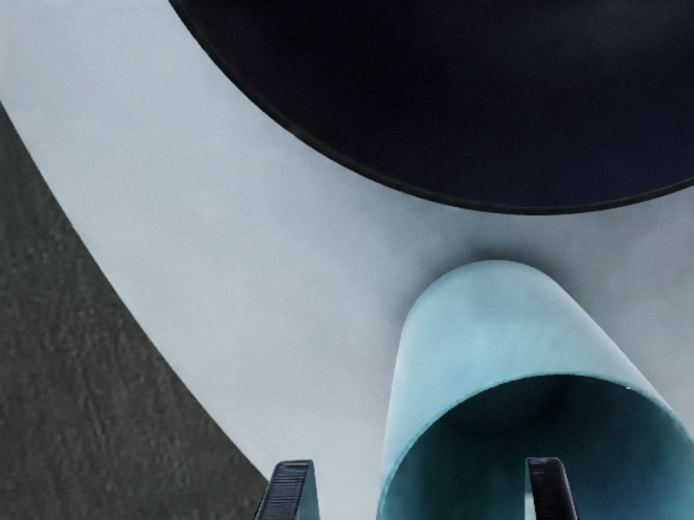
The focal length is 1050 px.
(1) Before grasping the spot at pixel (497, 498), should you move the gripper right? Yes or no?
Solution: yes
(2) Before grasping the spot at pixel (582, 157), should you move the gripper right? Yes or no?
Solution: yes
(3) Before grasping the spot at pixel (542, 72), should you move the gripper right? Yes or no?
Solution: yes
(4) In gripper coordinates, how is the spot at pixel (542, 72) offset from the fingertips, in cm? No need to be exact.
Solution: right: 3 cm, up: 6 cm, forward: 10 cm
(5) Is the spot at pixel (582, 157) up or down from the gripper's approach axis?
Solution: up
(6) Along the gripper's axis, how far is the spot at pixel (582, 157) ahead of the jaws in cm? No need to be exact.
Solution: 7 cm
